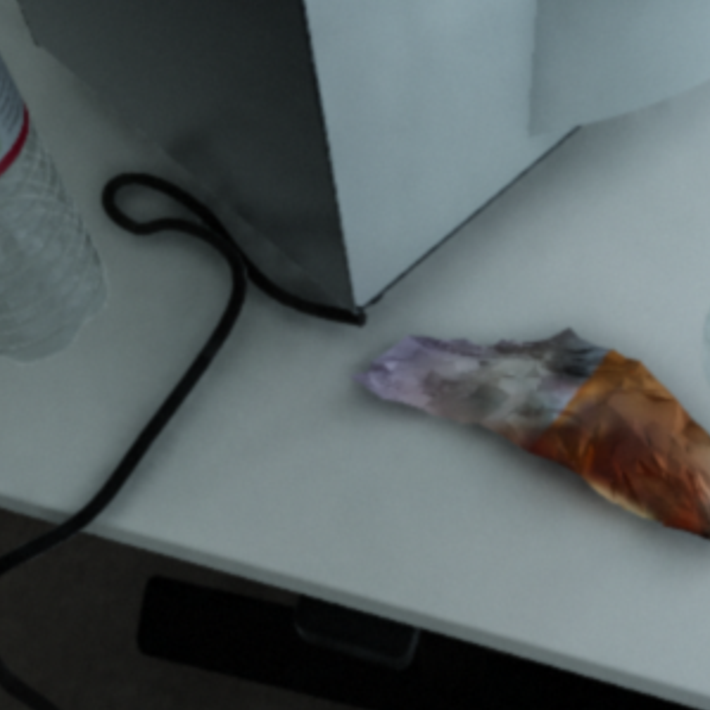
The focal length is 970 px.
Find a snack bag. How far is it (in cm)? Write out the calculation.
Pixel: (563, 373)
Opposite edges: (558, 462), (610, 349)
Span in pixels = √((610 − 558)² + (462 − 349)²) = 124 px
Real span ≈ 4.5 cm
Depth = focal length × real span ÷ span in pixels = 970 × 4.5 ÷ 124 = 35.2 cm
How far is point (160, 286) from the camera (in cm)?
39.6
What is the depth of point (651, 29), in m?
0.349
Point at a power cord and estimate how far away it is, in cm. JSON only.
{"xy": [214, 231], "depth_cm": 40.6}
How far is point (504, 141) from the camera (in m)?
0.363
